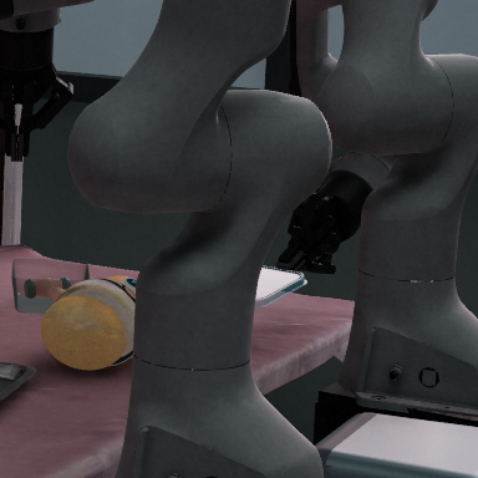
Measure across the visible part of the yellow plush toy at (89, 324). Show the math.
True size ~ 11.1 cm
Endpoints: (89, 278), (89, 369)
Size in pixels = 369 - 278 = 91 px
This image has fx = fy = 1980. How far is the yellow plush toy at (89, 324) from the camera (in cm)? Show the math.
Distance from the camera = focal length * true size / size in pixels = 1980 * 11.1 / 91 = 241.5 cm
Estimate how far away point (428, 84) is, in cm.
216.6
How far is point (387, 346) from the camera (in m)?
2.218
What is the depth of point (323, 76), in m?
2.654
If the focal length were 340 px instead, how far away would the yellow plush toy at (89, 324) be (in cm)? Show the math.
Distance from the camera = focal length * true size / size in pixels = 340 * 11.1 / 91 = 41.5 cm
